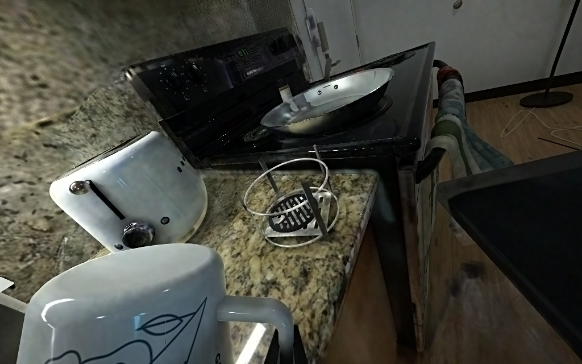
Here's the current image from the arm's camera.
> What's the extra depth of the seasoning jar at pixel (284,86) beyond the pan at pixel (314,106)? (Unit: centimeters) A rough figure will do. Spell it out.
nineteen centimetres
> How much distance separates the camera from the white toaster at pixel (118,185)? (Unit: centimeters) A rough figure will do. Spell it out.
twenty-nine centimetres
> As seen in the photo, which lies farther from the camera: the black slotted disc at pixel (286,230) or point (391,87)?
point (391,87)
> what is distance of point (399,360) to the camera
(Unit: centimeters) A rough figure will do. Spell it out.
seventy-five centimetres
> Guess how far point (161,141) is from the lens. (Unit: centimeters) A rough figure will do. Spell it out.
forty centimetres
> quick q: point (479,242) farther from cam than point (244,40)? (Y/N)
N
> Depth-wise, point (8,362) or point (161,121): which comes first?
point (8,362)
